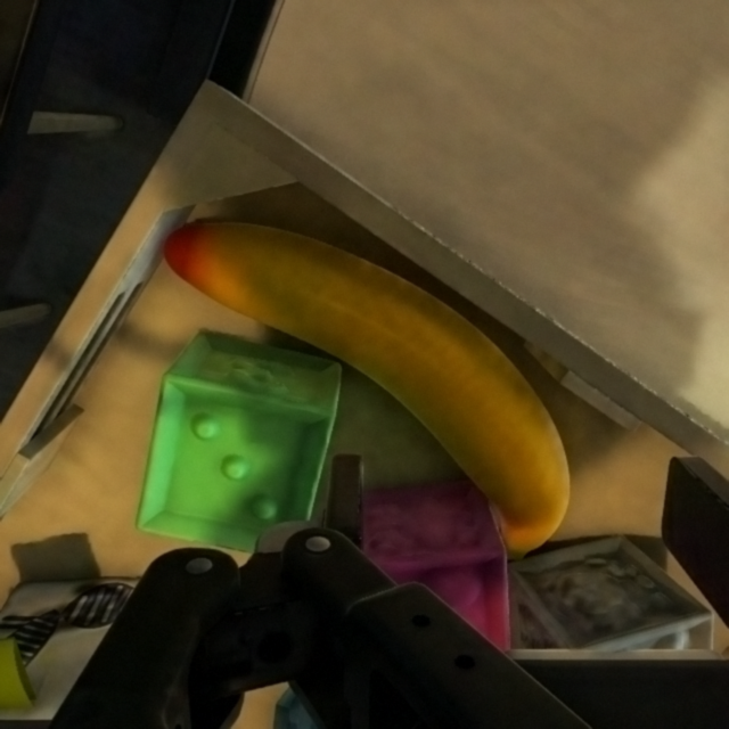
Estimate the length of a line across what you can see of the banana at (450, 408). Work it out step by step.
Physical span: about 15.0 cm
Edge pixels: (237, 223), (566, 509)
Span in pixels = sqrt((566 - 237)^2 + (509 - 223)^2) = 436 px
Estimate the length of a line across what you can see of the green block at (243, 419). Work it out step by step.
Physical span: about 7.5 cm
Edge pixels: (218, 546), (259, 344)
Span in pixels = sqrt((259 - 218)^2 + (546 - 344)^2) = 206 px
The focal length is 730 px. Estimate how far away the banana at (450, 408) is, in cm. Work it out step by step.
Distance from the camera = focal length * physical span / span in pixels = 730 * 15.0 / 436 = 25.1 cm
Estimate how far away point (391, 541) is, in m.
0.25
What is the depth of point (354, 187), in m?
0.21
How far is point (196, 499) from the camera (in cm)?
23.3
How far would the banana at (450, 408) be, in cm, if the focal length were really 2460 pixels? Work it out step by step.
Distance from the camera = focal length * physical span / span in pixels = 2460 * 15.0 / 436 = 84.6 cm
